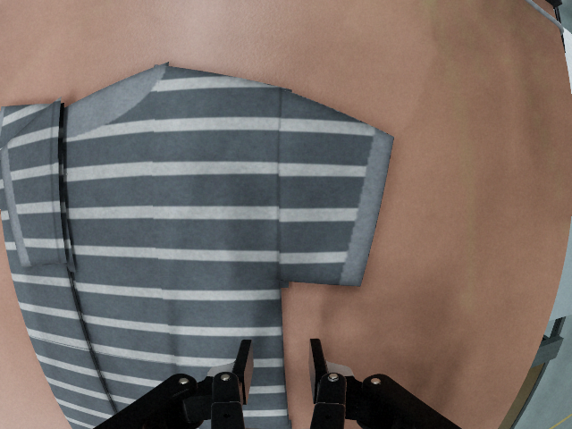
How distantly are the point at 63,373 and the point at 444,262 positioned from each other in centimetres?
32.7

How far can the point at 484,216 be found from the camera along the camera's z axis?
0.173 meters

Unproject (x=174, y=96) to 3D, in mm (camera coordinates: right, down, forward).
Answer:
(-67, -72, 153)

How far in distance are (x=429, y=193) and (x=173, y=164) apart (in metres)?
0.162

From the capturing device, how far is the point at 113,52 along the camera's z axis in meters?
0.151

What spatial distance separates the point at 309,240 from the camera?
0.165 metres

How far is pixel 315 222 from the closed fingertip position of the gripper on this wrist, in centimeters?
8.1

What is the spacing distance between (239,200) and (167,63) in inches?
3.95

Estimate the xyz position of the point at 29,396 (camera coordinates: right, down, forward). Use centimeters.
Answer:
(-29.9, 21.2, 18.2)

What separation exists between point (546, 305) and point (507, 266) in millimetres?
93

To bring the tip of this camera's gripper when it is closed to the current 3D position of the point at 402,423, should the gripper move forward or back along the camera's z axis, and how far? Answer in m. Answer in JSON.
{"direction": "back", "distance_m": 0.075}

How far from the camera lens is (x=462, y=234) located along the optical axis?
0.174m

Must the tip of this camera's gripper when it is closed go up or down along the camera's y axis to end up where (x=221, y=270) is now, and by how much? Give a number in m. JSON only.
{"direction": "up", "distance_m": 0.050}

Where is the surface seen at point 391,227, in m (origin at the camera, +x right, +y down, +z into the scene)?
(0.067, 0.008, 0.171)

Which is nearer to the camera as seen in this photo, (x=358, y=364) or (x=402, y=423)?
(x=402, y=423)

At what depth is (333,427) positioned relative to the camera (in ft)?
0.252

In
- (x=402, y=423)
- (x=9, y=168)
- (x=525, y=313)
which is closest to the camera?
(x=402, y=423)

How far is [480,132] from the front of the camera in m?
0.167

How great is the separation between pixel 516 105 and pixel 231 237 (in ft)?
0.791

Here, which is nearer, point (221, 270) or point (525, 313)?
point (221, 270)

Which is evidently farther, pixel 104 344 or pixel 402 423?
pixel 104 344

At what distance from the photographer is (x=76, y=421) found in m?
0.175

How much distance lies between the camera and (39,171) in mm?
145

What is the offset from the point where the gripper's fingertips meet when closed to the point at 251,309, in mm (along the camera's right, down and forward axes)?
(-18, -24, 11)

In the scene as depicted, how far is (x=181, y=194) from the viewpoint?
15.9cm

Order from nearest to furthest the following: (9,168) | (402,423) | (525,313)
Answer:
(402,423)
(9,168)
(525,313)

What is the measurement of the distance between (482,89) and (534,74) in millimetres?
81
